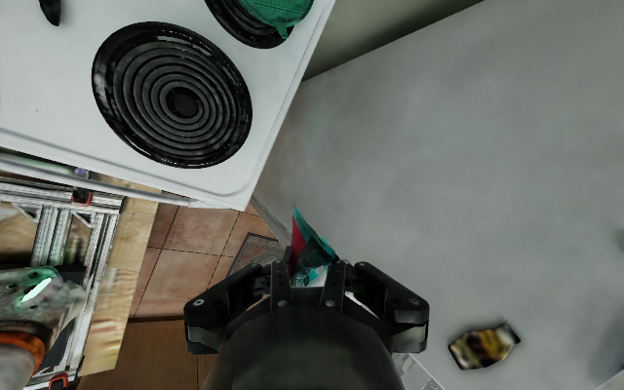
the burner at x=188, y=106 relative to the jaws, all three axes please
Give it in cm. left 23.0 centimetres, up 20.9 centimetres and forward 18.7 centimetres
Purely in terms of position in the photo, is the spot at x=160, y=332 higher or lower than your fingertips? lower
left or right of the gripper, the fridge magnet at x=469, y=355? right
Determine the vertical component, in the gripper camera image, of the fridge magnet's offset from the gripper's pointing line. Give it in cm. down 15.6 centimetres
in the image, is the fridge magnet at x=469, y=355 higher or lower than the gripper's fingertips lower
